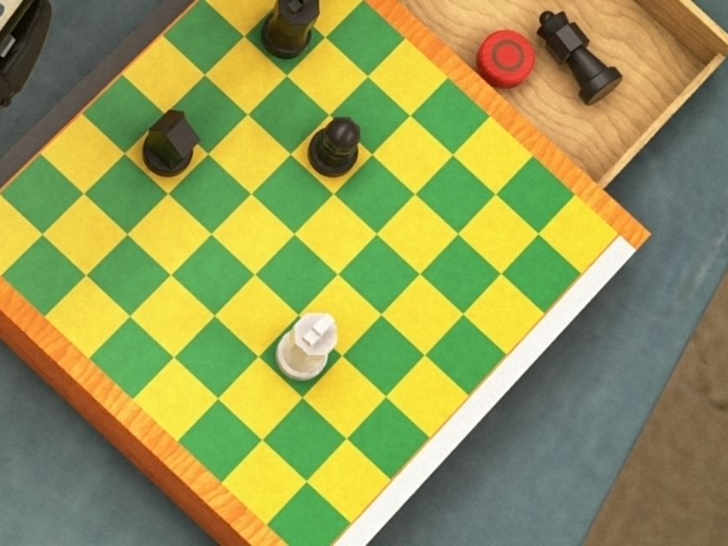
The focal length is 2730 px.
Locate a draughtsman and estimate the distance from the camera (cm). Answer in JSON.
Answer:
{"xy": [499, 50], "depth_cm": 126.7}

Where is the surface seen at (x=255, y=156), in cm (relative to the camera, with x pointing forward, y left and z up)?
(120.4, 4.8, 5.1)

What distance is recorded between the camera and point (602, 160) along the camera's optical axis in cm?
127.4

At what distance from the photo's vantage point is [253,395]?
46.26 inches

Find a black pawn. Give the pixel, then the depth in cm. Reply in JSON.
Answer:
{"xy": [344, 140], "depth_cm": 117.8}

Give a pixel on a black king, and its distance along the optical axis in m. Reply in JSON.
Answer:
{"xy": [284, 29], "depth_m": 1.190}

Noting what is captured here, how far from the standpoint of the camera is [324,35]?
1225 mm

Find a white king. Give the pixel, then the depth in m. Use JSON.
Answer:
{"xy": [307, 361], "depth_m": 1.154}

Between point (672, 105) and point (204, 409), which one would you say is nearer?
point (204, 409)

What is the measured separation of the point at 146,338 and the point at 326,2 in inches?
7.00

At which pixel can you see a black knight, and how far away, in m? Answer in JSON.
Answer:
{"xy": [159, 156], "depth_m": 1.185}

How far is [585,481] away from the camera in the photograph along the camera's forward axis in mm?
1237

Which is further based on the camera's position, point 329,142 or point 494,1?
point 494,1

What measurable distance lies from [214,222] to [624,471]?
2.832 feet

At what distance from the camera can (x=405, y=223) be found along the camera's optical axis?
1.208 metres

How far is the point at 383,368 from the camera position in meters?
1.189

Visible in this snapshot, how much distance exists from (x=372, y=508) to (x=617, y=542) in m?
0.838

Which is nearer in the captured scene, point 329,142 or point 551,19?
point 329,142

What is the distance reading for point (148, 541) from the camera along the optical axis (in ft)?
3.914

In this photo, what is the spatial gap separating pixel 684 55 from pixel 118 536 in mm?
354

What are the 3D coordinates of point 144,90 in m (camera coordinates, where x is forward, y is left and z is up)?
(1.203, 0.097, 0.080)

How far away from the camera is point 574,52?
1269 mm

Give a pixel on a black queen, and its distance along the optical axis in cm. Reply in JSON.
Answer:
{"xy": [564, 51], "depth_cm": 126.8}
